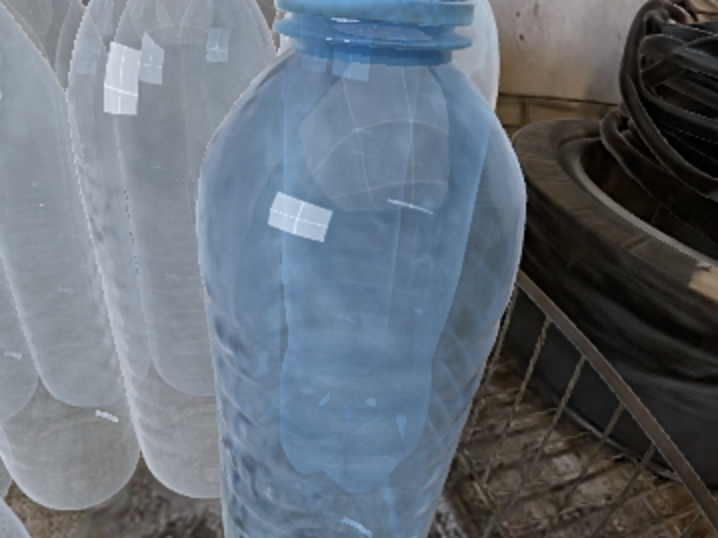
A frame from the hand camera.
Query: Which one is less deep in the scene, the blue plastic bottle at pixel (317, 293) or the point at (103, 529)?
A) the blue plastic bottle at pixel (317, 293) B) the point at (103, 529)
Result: A
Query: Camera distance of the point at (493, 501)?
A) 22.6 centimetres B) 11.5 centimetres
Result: A
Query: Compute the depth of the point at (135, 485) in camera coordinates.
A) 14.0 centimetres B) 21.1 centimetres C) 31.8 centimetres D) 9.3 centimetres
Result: B
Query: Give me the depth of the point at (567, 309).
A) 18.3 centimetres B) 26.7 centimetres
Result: B
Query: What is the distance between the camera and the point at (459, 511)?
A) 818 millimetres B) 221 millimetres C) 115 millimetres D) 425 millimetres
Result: B
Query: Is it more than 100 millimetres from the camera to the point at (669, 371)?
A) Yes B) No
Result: A
